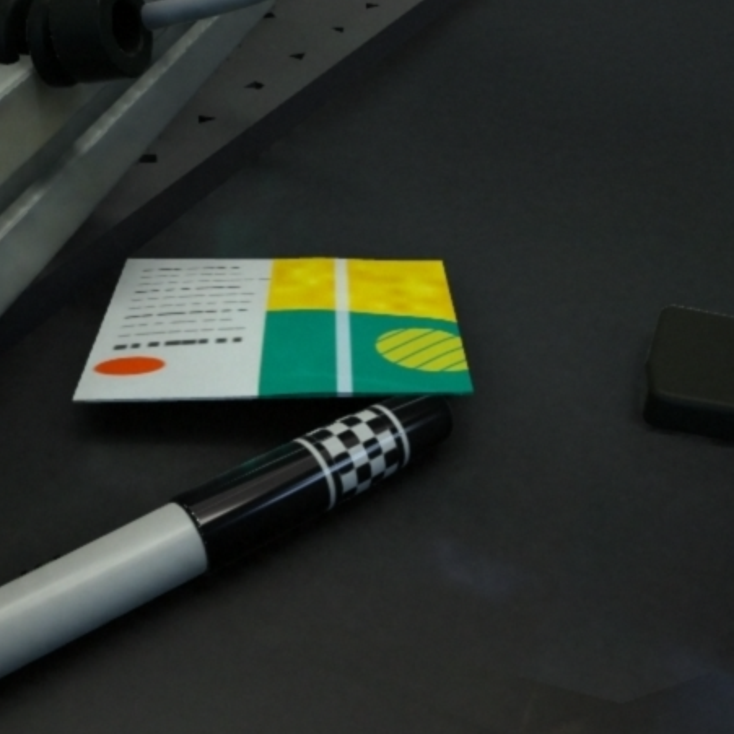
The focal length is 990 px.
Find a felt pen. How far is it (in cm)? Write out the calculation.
Pixel: (59, 599)
Edges: (108, 533), (142, 603)
Size in pixels = sqrt((142 - 108)**2 + (603 - 533)**2) = 78 px
True size ~ 1.1 cm
Distance = focal length * true size / size in pixels = 990 * 1.1 / 78 = 14.0 cm
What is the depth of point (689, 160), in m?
0.27
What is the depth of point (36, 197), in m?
0.20
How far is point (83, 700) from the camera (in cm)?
13.6
